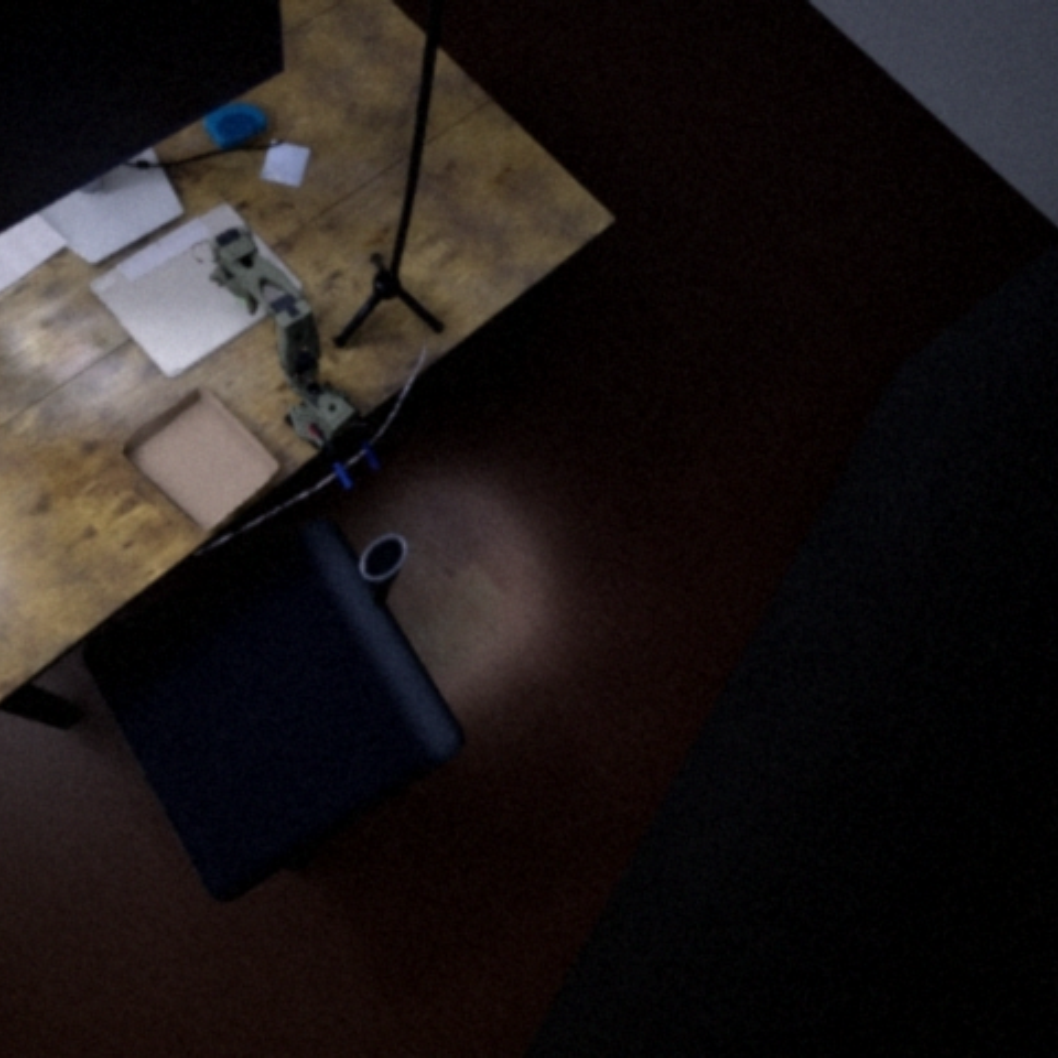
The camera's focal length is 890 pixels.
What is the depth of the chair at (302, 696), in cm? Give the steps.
Physical size ≈ 47.5 cm
Opposite edges: (144, 780), (409, 640)
Size in pixels = √((409 - 144)² + (780 - 640)²) = 300 px
Distance = focal length × physical size / size in pixels = 890 × 47.5 / 300 = 140.9 cm
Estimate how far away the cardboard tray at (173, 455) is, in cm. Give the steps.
Physical size ≈ 19.6 cm
Opposite edges: (156, 414), (244, 502)
Size in pixels = √((244 - 156)² + (502 - 414)²) = 124 px
Distance = focal length × physical size / size in pixels = 890 × 19.6 / 124 = 140.7 cm
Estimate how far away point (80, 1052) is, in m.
1.67
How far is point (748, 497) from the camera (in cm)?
227.1
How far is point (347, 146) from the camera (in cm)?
166.0
